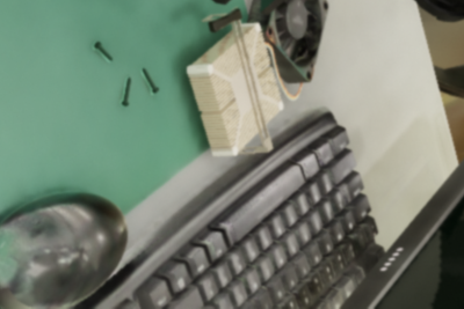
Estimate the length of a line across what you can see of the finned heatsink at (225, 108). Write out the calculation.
Real size: about 7.3 cm
Edges: (209, 49), (238, 151)
Size in pixels = sqrt((238 - 209)^2 + (151 - 49)^2) = 106 px
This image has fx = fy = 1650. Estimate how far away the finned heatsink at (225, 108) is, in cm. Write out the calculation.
Depth = focal length * real size / size in pixels = 1650 * 7.3 / 106 = 113.6 cm
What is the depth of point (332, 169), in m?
1.252
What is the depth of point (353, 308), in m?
1.132
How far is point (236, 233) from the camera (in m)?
1.131
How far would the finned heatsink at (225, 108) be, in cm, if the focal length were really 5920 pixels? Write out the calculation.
Depth = focal length * real size / size in pixels = 5920 * 7.3 / 106 = 407.7 cm
